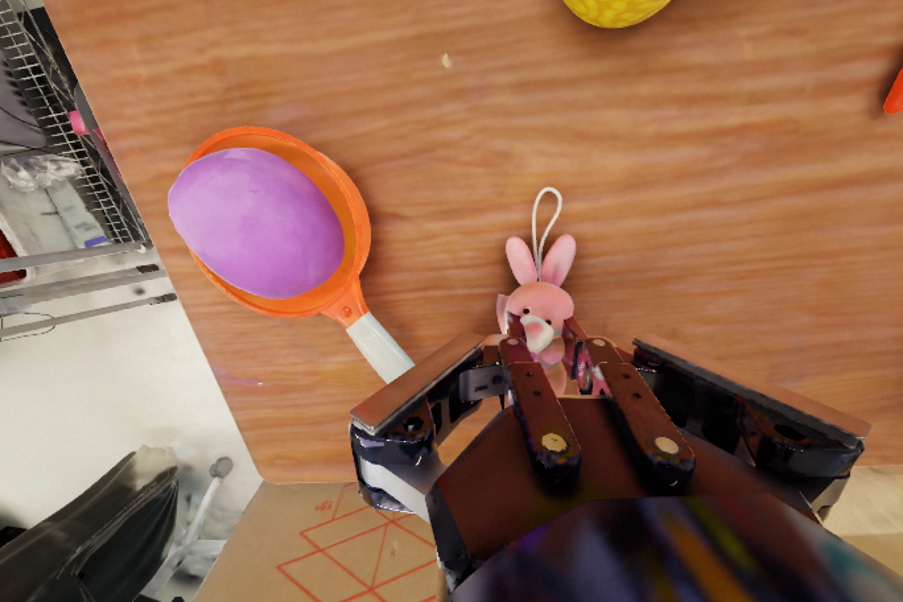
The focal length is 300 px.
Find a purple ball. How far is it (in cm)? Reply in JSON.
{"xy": [215, 196], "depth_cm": 11.2}
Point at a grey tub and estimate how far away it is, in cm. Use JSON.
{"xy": [3, 126], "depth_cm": 68.0}
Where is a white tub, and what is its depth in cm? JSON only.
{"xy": [16, 214], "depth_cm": 73.8}
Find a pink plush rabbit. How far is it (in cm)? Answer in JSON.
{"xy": [540, 305], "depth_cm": 15.1}
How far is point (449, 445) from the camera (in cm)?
22.3
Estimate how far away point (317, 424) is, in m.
0.223
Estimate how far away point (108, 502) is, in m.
0.965
